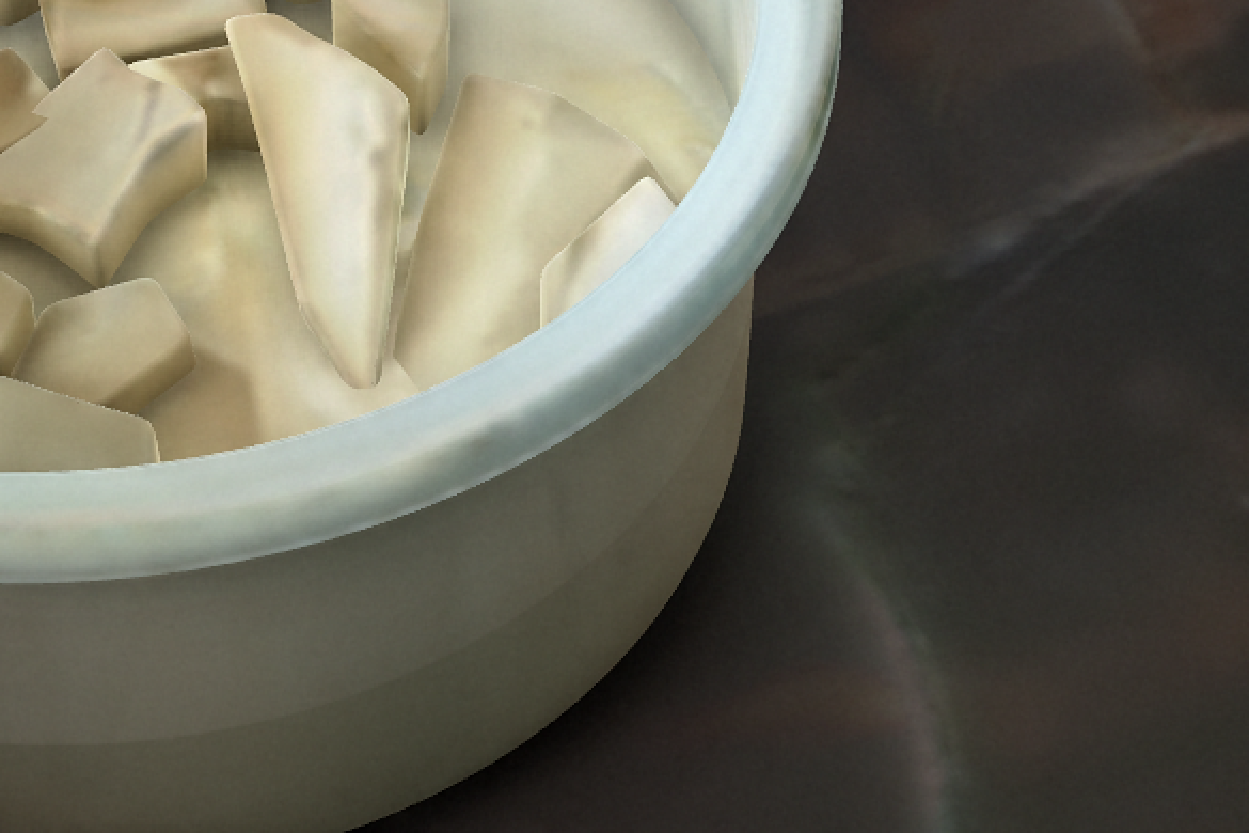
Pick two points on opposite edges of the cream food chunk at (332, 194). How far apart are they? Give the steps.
Real size ≈ 2.1 cm
Edge pixels: (275, 210), (405, 175)
Size in pixels = √((405 − 275)² + (210 − 175)²) = 135 px
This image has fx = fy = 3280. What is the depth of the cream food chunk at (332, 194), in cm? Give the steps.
Distance = focal length × real size / size in pixels = 3280 × 2.1 / 135 = 51.0 cm
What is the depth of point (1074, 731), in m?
0.53
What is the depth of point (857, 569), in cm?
55.3
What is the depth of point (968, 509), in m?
0.56
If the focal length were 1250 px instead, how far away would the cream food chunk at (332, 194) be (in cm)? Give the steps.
Distance = focal length × real size / size in pixels = 1250 × 2.1 / 135 = 19.4 cm
